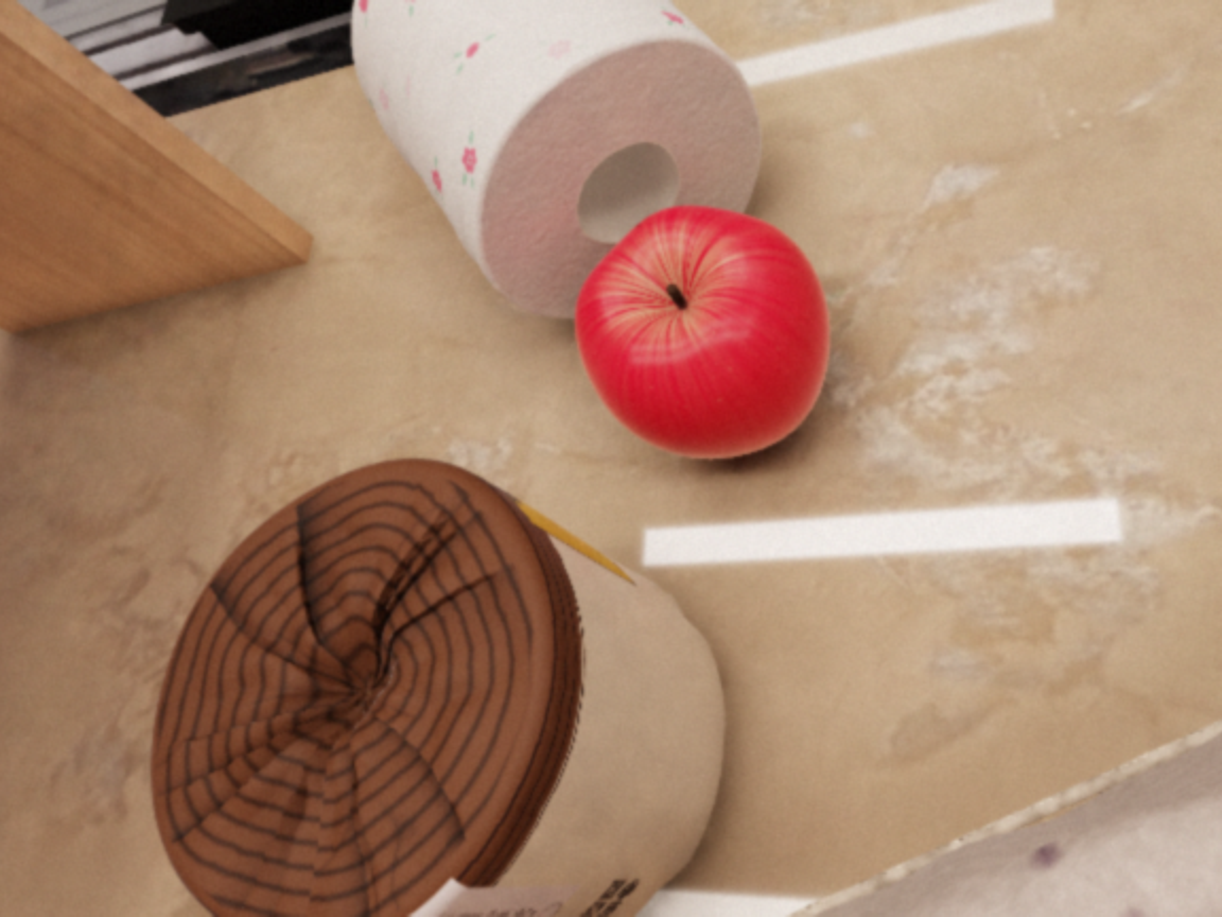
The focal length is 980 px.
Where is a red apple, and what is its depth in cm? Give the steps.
Location: (696, 366)
Endpoints: (574, 332), (828, 332)
Size in the image = 828 − 574 = 254 px
Actual size ≈ 7.7 cm
Depth = focal length × actual size ÷ size in the image = 980 × 7.7 ÷ 254 = 29.7 cm
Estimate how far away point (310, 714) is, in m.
0.23
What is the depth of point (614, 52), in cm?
28.7
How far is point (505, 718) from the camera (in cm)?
20.5
